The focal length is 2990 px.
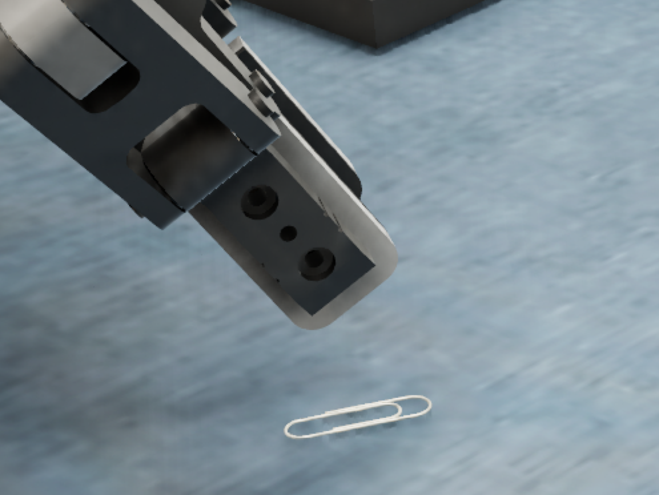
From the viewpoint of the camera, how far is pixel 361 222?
1.666 ft

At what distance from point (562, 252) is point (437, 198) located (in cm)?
3.8

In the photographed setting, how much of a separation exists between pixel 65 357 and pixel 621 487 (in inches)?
4.75

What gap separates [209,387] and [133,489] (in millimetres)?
36

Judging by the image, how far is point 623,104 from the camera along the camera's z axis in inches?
25.93

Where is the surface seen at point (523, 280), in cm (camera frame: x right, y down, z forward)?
(3.8, 0.6, 59.1)

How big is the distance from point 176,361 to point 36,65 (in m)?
0.151

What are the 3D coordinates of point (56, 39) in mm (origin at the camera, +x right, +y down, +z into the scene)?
(-39, -30, 430)

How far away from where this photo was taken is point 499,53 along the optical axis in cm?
68.9

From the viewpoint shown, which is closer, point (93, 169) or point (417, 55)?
point (93, 169)

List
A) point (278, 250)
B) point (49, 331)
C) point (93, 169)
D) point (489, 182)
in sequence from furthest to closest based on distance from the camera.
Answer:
point (489, 182) → point (49, 331) → point (278, 250) → point (93, 169)

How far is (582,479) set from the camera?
524 millimetres

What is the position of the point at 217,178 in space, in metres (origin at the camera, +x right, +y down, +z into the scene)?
(-0.018, -0.011, 0.470)

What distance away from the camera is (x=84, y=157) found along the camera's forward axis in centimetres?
45.1

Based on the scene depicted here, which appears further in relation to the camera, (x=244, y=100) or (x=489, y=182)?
(x=489, y=182)

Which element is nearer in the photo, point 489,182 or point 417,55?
point 489,182

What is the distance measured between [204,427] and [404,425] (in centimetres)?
3.7

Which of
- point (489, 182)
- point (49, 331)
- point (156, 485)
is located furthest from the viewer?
point (489, 182)

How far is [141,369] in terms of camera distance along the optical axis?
1.884 feet

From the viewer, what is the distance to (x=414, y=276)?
1.959 ft

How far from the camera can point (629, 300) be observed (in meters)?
0.580

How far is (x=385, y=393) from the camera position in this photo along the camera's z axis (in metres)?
0.557
